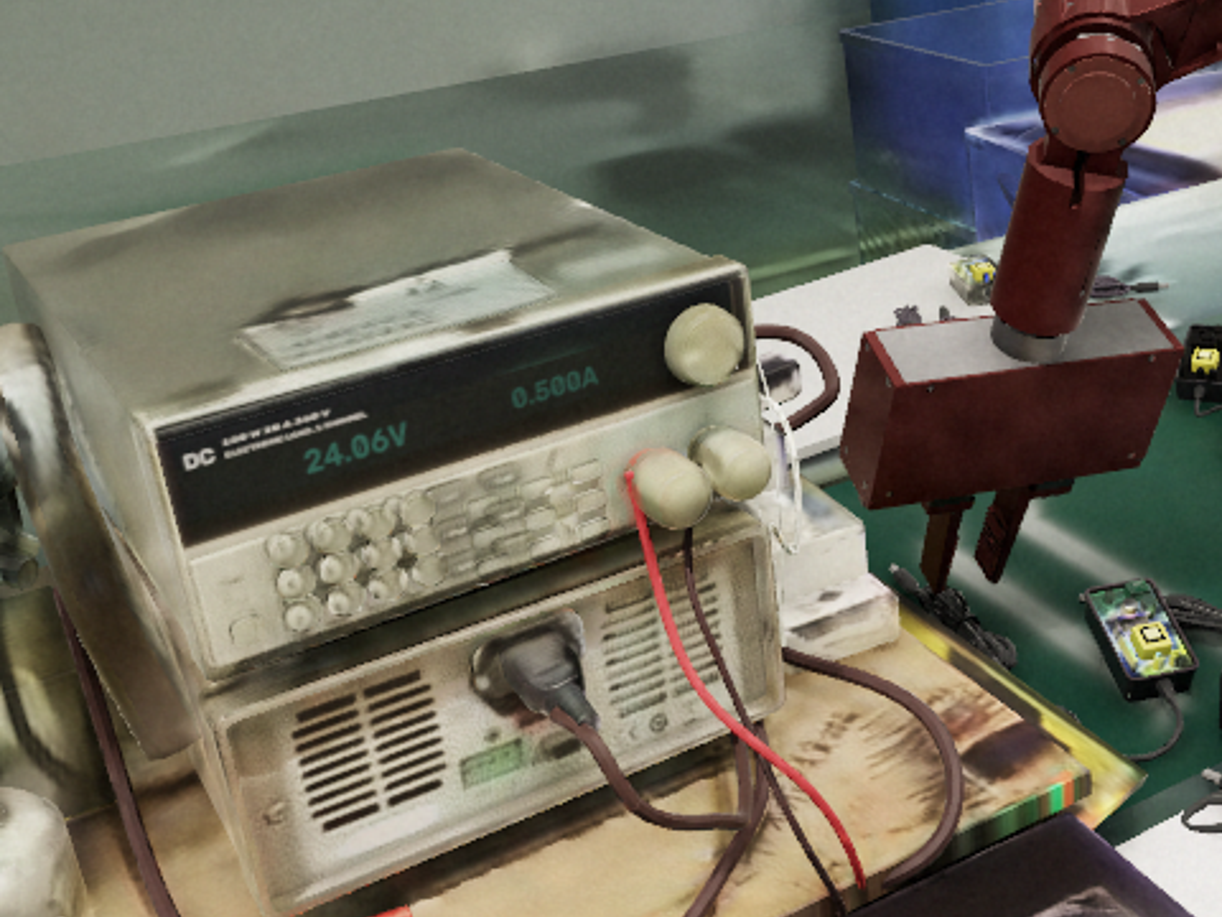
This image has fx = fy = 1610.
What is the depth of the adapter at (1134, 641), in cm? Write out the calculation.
Actual size ~ 4.4 cm
Edge pixels: (1104, 657), (1176, 621)
Size in pixels = sqrt((1176 - 1104)**2 + (657 - 621)**2) = 80 px
Depth = focal length * actual size / size in pixels = 1610 * 4.4 / 80 = 88.6 cm
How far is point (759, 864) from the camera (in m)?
0.64
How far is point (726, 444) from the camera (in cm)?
60.9
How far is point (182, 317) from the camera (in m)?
0.61
